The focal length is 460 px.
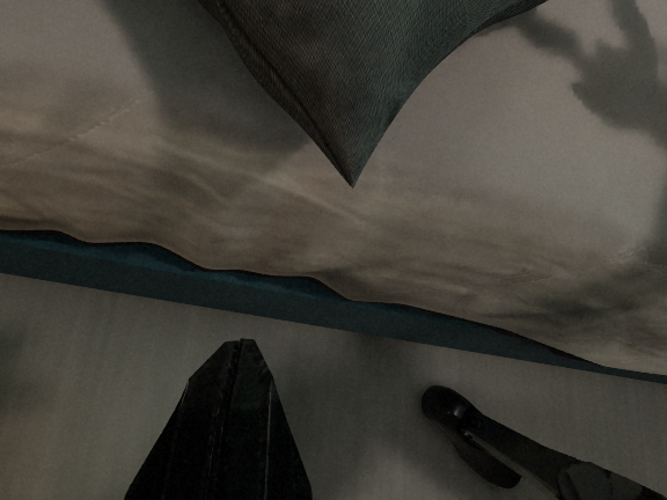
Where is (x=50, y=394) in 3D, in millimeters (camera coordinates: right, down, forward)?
(-356, 181, 552)

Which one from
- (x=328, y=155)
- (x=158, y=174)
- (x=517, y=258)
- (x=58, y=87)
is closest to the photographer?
(x=328, y=155)

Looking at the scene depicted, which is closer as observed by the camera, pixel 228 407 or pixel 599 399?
pixel 228 407

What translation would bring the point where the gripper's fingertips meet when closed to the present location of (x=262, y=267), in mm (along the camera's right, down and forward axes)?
(-43, -8, 312)

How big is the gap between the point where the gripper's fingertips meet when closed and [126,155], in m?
0.216

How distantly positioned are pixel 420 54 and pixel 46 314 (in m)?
0.585

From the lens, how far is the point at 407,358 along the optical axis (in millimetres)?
767

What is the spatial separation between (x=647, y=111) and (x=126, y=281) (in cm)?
54.0

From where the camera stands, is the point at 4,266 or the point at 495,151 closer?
the point at 495,151

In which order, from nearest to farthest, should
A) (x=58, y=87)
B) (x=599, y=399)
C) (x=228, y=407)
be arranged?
(x=228, y=407)
(x=58, y=87)
(x=599, y=399)

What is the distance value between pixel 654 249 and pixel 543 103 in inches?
5.85

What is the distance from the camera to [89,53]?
0.239 meters

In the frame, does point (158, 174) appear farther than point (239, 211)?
No

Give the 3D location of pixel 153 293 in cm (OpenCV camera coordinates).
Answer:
(-23.5, 5.7, 58.4)

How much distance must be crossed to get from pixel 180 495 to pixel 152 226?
1.061 ft

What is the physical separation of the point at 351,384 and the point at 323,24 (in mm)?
627

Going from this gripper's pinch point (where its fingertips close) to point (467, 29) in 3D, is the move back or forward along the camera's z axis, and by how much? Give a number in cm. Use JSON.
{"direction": "forward", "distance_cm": 10.4}

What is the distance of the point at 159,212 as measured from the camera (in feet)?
1.134

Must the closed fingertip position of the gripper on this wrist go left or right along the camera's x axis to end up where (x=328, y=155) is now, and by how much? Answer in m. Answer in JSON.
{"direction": "right", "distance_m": 0.022}

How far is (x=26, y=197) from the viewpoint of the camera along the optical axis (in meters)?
0.322

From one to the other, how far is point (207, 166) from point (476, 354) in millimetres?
663

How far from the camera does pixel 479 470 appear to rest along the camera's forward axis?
2.451 feet

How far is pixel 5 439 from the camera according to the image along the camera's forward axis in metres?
0.521

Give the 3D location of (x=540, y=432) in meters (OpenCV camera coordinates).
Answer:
(0.351, 0.313, 0.832)

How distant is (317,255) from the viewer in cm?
38.5

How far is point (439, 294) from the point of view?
1.488 ft

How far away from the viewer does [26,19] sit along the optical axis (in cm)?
23.0
